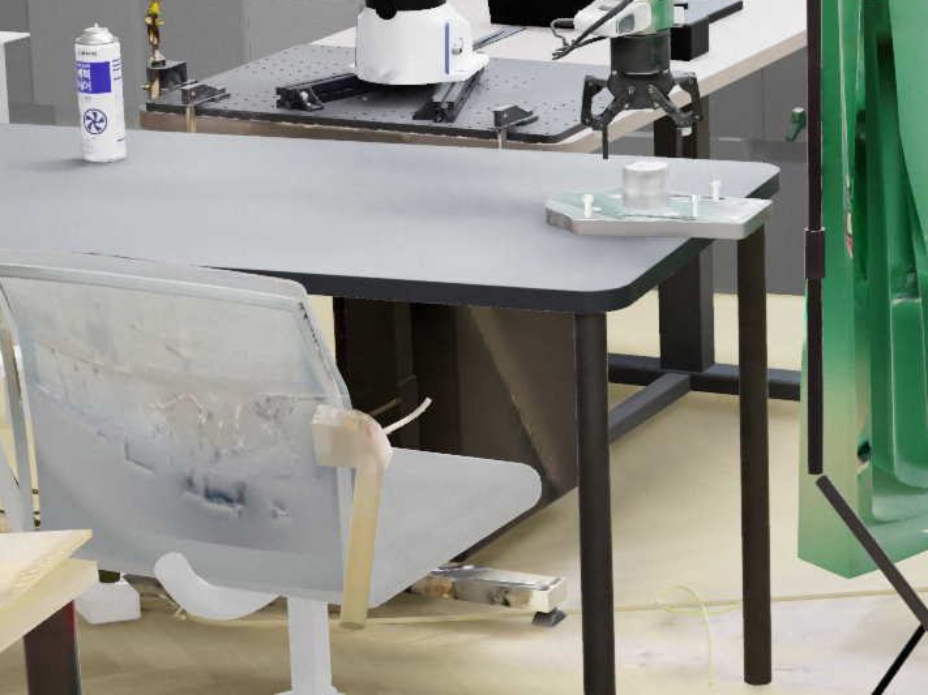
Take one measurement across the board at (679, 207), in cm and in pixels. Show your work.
True size ≈ 28.5 cm
Edges: (545, 204), (772, 210)
Size in pixels = √((772 − 545)² + (210 − 204)²) = 227 px
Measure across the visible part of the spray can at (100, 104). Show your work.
True size ≈ 19.0 cm
Edges: (95, 23), (104, 162)
Size in pixels = √((104 − 95)² + (162 − 23)²) = 139 px
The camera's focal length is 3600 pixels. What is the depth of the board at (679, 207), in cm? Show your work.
Distance from the camera = focal length × true size ÷ size in pixels = 3600 × 28.5 ÷ 227 = 452.0 cm
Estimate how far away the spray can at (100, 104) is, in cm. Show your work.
Distance from the camera = focal length × true size ÷ size in pixels = 3600 × 19.0 ÷ 139 = 492.1 cm
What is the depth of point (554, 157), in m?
4.876
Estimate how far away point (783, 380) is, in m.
6.150
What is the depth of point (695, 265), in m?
6.172
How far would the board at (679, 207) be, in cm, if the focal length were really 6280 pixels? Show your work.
Distance from the camera = focal length × true size ÷ size in pixels = 6280 × 28.5 ÷ 227 = 788.5 cm
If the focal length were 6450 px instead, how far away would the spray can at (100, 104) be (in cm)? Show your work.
Distance from the camera = focal length × true size ÷ size in pixels = 6450 × 19.0 ÷ 139 = 881.7 cm
